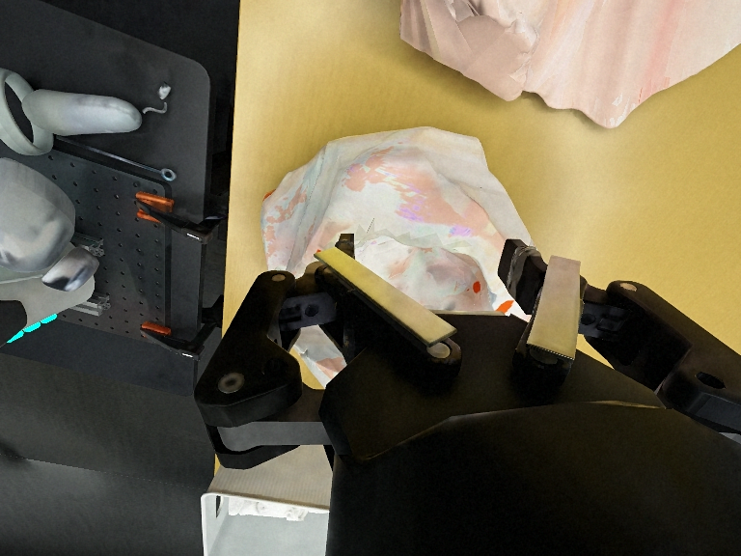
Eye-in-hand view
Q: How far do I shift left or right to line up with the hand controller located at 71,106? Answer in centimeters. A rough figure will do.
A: 36 centimeters left.
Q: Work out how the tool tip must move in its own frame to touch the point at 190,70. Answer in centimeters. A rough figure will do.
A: 24 centimeters left; 10 centimeters up; 26 centimeters forward.
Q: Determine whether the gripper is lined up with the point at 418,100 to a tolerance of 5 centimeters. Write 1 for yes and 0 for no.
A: 0
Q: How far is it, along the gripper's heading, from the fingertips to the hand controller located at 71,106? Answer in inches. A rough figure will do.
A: 9 inches.
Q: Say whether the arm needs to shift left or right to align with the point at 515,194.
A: Right.
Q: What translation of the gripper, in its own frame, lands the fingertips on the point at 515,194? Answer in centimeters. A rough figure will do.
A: 15 centimeters right; 3 centimeters down; 22 centimeters forward.
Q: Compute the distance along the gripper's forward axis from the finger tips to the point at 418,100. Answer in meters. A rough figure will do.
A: 0.23 meters.
